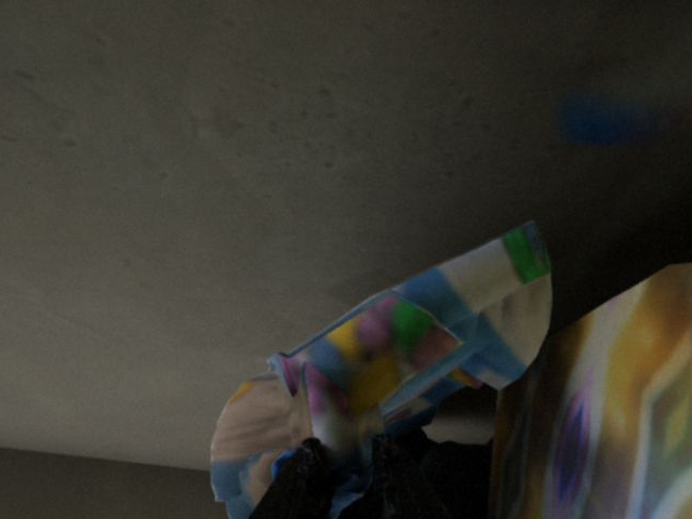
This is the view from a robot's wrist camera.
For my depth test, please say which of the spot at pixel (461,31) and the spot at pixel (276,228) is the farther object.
The spot at pixel (276,228).
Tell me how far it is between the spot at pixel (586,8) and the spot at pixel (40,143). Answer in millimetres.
154 mm.
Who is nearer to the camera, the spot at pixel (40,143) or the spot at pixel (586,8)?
The spot at pixel (586,8).
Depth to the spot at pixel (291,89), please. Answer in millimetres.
148 mm.
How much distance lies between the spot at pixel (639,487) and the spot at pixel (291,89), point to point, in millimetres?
115 mm.
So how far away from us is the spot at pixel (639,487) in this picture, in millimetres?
113 mm.
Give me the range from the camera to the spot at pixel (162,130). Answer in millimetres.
168 mm.
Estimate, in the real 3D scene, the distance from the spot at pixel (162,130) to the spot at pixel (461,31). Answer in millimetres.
88 mm.
